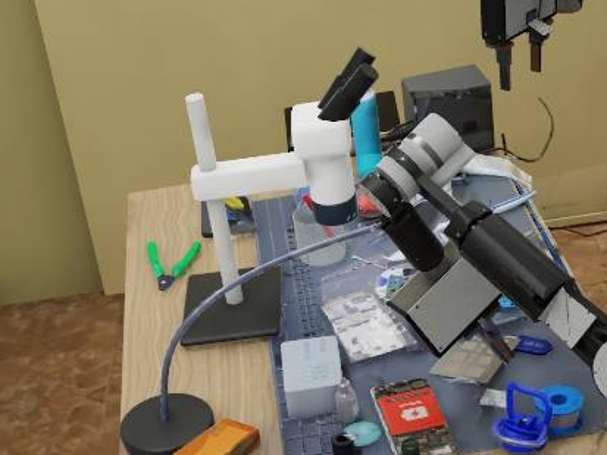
In this image, which is closer: point (2, 232) or the gooseneck lamp at (155, 439)? gooseneck lamp at (155, 439)
At what distance from the camera does the phone at (400, 420) appear, in feet? Digits only. 5
What's the distance between point (83, 125) and the phone at (400, 420), in feet? Digits only. 6
